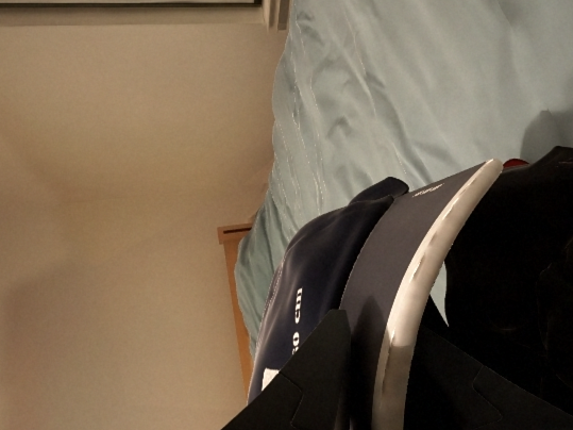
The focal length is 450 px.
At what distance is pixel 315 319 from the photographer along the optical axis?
0.473 feet

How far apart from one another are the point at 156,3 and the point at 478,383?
1556mm

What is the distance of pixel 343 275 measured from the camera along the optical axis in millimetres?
146

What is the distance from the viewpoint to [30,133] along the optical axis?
5.753 ft

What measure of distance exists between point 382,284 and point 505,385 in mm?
35

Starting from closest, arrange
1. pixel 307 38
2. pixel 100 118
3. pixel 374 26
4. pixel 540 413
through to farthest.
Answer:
pixel 540 413 < pixel 374 26 < pixel 307 38 < pixel 100 118

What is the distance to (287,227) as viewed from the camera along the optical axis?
4.401 ft

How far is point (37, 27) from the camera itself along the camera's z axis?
4.450ft

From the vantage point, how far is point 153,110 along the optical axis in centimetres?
174.0

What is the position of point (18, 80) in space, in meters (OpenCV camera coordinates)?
(-0.827, -0.417, 1.520)

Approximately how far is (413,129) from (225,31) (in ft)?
3.872

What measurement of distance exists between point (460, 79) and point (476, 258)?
17.1 centimetres

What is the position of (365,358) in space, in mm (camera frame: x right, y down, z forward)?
(15, 28, 85)

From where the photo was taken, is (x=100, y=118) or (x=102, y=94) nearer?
(x=102, y=94)

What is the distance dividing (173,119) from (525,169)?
1733mm

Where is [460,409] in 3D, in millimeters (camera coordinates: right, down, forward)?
(24, 26, 58)

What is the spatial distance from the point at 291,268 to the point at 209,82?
5.157 feet

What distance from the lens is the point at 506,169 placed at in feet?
0.710

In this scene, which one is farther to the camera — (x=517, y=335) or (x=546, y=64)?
(x=546, y=64)

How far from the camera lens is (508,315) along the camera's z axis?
0.187 meters

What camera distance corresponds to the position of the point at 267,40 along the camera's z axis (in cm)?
151.8

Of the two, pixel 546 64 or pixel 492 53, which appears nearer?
pixel 546 64

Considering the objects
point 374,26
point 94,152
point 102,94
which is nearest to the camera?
point 374,26
